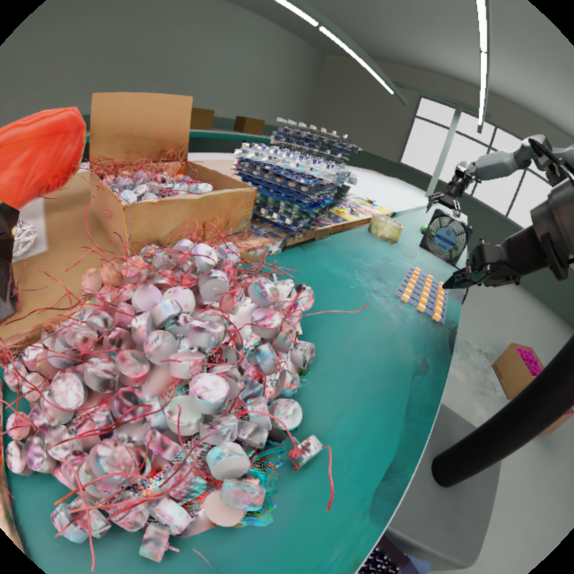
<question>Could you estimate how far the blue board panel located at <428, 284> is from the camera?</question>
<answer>431 mm</answer>
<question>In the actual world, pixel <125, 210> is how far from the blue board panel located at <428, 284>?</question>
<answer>482 mm</answer>
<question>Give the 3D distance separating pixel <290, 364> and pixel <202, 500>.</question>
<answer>135 mm</answer>
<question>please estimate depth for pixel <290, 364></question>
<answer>220 mm</answer>
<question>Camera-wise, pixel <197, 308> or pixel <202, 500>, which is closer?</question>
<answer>Pixel <202, 500></answer>
